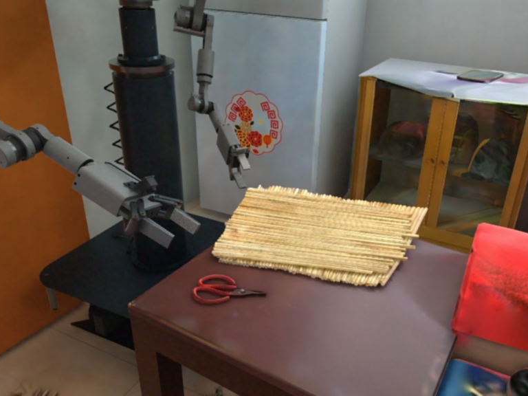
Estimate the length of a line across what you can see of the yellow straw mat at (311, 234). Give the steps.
Actual size ~ 49.1 cm
Opposite edges: (227, 222), (414, 250)
Size in the image = sqrt((414 - 227)**2 + (250 - 222)**2) = 189 px
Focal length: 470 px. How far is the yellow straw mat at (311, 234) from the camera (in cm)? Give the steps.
Depth = focal length * actual size / size in the image = 470 * 49.1 / 189 = 122.1 cm
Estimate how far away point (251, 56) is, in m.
1.810
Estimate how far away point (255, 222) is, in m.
1.274
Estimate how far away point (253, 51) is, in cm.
179.9
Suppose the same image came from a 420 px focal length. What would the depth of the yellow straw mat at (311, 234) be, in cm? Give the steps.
Depth = focal length * actual size / size in the image = 420 * 49.1 / 189 = 109.1 cm
